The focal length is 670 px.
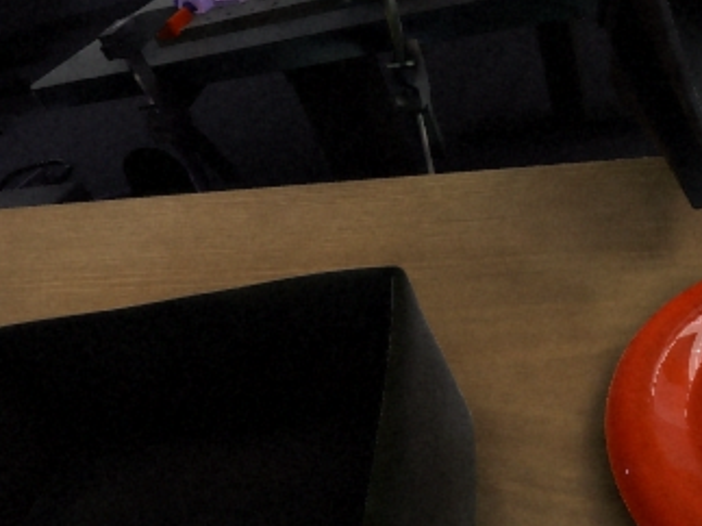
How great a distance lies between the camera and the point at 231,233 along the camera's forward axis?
0.383 m

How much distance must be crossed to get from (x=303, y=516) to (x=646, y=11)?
20.0 centimetres

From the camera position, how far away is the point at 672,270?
9.37 inches

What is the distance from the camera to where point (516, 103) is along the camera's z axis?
6.166ft

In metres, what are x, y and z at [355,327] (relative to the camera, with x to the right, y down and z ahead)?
(0.002, 0.020, 0.209)

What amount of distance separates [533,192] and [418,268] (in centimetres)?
6.7

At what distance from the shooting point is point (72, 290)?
1.307 ft

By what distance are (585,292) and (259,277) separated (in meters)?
0.162

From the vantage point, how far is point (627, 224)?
266mm

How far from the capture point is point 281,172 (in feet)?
6.790

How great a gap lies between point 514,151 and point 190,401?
155.3 cm

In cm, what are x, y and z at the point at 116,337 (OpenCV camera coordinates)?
(-7.8, 2.5, 23.4)

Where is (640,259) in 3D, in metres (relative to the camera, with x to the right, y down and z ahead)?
(0.112, -0.001, 0.249)

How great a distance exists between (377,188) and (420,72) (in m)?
0.182

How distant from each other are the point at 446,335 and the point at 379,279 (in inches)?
2.92

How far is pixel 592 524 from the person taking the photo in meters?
0.179

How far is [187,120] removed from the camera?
652 millimetres

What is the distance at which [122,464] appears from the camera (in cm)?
26.0
